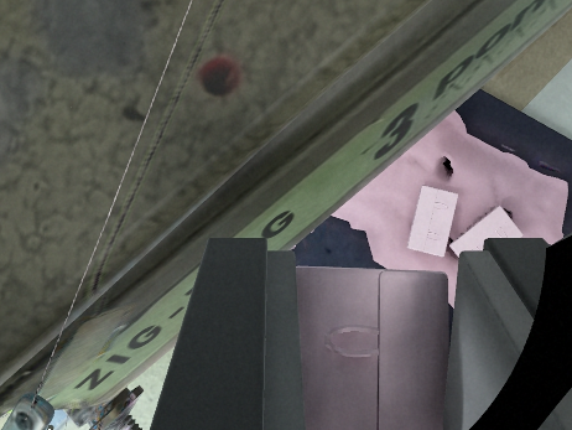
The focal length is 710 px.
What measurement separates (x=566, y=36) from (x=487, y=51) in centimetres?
25.4

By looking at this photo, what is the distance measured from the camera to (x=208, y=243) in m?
0.08

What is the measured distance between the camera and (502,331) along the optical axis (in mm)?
64

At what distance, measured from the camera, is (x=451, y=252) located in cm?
38.2

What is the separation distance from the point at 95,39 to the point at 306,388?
0.07m

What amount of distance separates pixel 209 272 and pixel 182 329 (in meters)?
0.01

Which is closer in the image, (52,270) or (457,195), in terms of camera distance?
(52,270)

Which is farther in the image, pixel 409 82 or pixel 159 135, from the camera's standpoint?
pixel 409 82

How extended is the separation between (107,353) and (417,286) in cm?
9.2

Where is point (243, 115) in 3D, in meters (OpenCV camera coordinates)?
(-0.008, -0.017, 0.124)

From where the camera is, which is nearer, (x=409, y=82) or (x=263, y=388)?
(x=263, y=388)

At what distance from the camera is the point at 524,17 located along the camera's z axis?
172 mm

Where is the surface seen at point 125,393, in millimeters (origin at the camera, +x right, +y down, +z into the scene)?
(-50, 56, 223)

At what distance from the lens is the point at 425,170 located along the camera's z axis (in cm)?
37.2

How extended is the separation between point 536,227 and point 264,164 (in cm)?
27.9

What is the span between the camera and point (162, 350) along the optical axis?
18.8 centimetres

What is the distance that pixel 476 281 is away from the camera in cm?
7.2

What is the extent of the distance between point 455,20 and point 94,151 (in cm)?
7.8

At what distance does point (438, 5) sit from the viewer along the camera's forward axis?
0.14 meters

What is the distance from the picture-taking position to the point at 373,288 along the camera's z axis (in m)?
0.09

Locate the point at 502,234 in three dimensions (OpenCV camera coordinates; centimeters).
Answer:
(11.2, 1.0, 37.0)

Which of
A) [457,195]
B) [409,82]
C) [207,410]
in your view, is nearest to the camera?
[207,410]

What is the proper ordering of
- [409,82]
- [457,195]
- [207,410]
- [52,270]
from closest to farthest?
1. [207,410]
2. [52,270]
3. [409,82]
4. [457,195]
